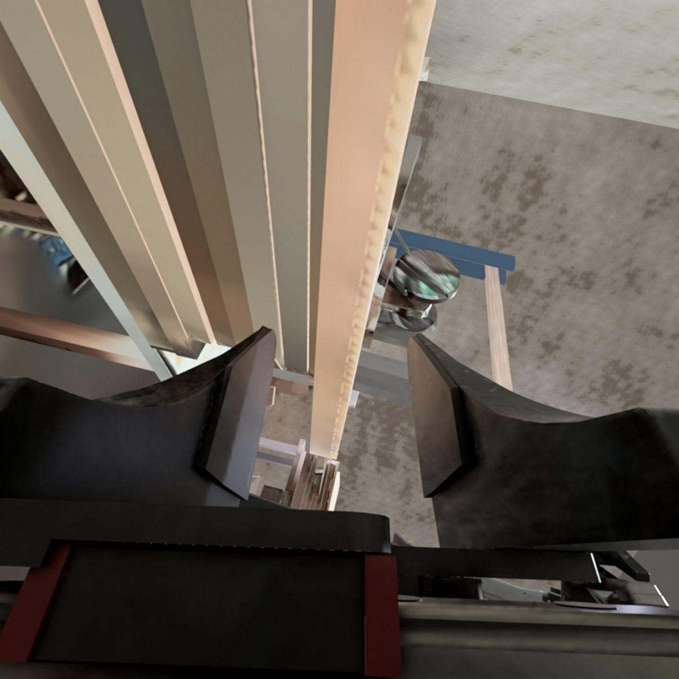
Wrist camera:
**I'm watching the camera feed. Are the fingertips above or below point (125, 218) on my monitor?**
Below.

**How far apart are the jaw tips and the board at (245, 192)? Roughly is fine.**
6 cm.

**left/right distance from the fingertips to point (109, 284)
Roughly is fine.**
Left: 13 cm.

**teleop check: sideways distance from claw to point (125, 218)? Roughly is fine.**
Left: 9 cm.

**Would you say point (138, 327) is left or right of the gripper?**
Left.

